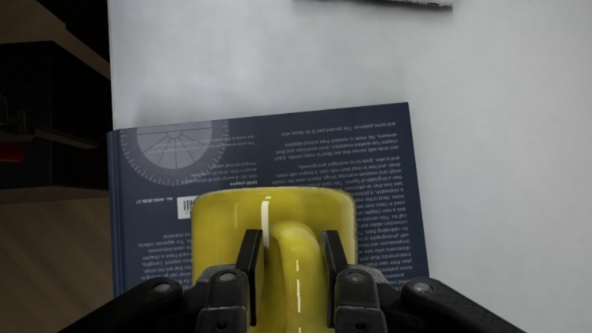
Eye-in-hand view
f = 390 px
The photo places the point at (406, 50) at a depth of 314 mm.
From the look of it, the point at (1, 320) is 981 mm from the camera.
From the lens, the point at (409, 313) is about 110 mm away.
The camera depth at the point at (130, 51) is 313 mm.
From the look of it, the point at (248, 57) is 313 mm from the camera.
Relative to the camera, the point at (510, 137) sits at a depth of 308 mm.
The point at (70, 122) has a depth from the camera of 609 mm.
